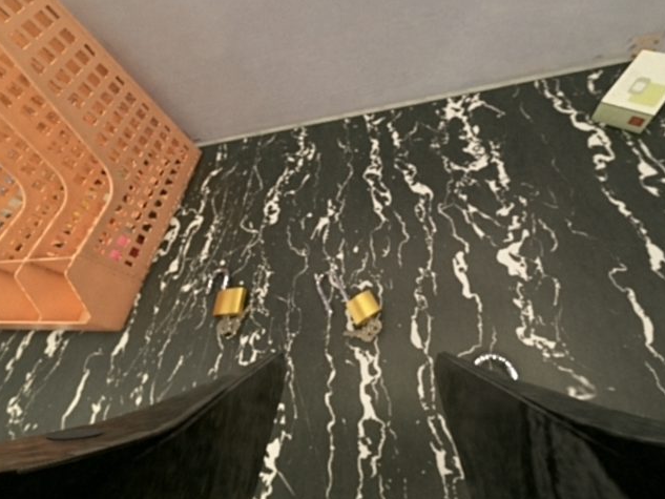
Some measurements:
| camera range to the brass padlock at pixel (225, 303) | 14.0 inches |
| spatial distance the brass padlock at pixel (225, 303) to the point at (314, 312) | 4.4 inches |
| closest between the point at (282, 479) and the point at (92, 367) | The point at (282, 479) |
